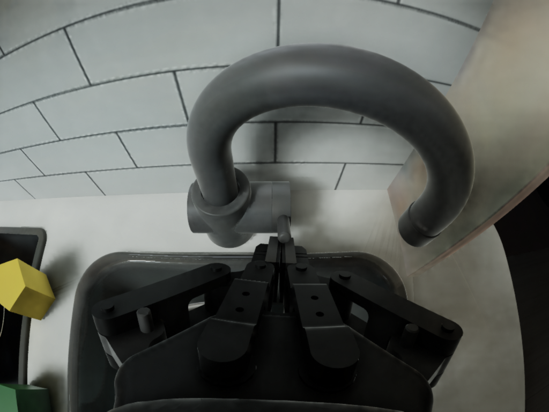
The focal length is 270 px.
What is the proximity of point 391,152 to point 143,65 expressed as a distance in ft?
0.516

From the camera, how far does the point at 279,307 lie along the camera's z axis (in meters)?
0.218

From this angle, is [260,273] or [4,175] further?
[4,175]

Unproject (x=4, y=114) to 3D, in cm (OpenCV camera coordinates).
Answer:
(-18.3, -6.2, 11.0)

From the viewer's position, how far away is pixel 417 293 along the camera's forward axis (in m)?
0.169

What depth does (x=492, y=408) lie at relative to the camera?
0.117m

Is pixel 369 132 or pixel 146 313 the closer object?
pixel 146 313

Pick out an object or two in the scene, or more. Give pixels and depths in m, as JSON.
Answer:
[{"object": "tap spout", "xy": [258, 84], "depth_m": 0.072}, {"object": "yellow block", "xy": [20, 298], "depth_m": 0.122}, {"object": "faucet", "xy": [237, 229], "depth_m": 0.163}, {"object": "tap lever", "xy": [284, 214], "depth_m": 0.157}]

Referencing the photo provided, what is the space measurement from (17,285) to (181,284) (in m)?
0.149

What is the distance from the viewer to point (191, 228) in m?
0.161

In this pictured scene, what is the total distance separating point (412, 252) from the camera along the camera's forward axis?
0.554ft

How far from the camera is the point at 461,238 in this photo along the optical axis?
0.117 metres

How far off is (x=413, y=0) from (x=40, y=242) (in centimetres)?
30.7

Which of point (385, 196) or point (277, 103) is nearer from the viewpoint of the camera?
point (277, 103)

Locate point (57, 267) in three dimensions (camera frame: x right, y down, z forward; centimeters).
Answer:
(-18.1, 5.1, 17.2)

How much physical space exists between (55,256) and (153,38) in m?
0.195

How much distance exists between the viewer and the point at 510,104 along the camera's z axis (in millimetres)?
77

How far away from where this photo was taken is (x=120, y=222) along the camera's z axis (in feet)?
0.636
